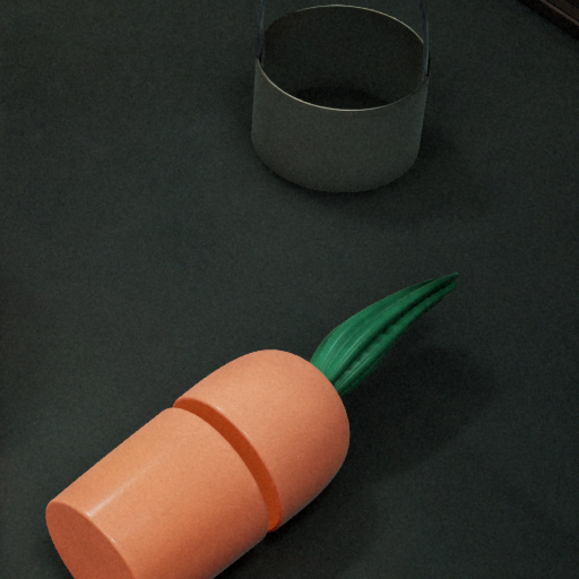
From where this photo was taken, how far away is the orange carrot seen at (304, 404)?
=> 40.2 centimetres
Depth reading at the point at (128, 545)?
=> 37.2 centimetres
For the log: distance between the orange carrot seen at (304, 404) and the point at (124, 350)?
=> 7.7 centimetres
